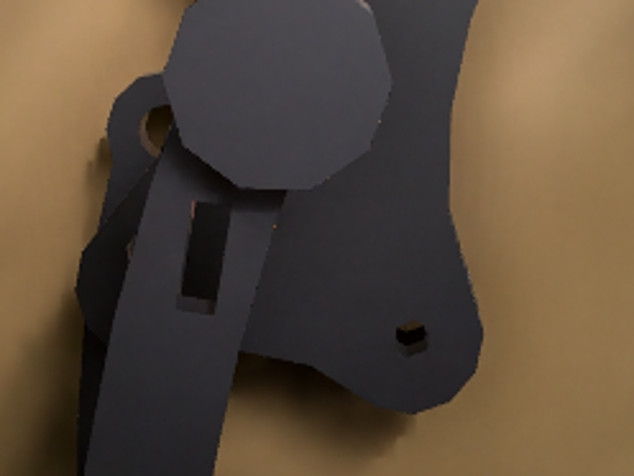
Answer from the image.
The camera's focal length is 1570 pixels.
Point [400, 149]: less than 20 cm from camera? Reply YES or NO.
YES
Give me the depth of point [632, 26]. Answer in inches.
4.5 in
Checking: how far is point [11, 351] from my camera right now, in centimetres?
12.3 cm
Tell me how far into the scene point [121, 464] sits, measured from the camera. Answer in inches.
3.2 in
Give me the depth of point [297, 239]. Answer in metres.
0.109 m
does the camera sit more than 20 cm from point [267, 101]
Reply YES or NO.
NO
